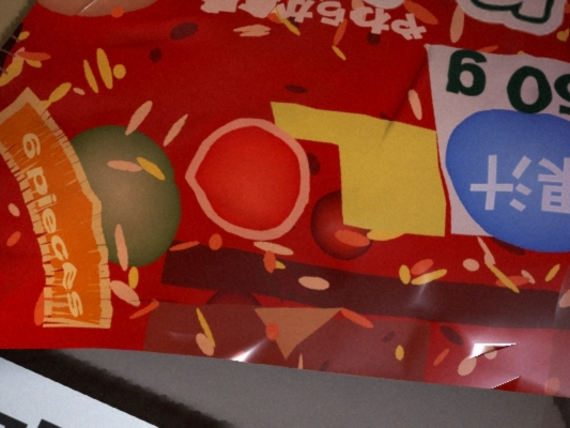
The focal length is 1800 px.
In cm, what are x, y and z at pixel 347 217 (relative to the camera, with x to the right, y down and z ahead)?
(1.3, 0.1, 38.4)

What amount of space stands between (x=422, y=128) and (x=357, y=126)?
1.4 cm

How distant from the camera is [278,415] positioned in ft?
1.421

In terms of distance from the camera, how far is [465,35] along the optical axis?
396 mm

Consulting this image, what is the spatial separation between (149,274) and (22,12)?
0.116 meters

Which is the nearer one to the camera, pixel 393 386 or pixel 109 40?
pixel 109 40

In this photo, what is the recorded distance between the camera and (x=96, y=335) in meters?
0.381

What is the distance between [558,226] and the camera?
1.257ft

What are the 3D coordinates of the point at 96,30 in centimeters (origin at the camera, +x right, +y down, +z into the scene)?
(-4.2, -4.1, 40.4)

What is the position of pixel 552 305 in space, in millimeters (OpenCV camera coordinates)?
(57, 19, 381)

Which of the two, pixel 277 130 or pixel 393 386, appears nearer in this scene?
pixel 277 130

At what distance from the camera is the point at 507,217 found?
0.384 metres

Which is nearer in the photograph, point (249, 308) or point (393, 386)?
point (249, 308)

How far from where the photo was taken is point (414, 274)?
383 millimetres

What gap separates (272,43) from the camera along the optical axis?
396 mm

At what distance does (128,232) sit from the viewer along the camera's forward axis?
383mm

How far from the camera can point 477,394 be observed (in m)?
0.430

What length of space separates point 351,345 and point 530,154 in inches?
2.22

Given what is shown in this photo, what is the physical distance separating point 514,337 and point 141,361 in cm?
10.3

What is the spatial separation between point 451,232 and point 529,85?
0.038 m
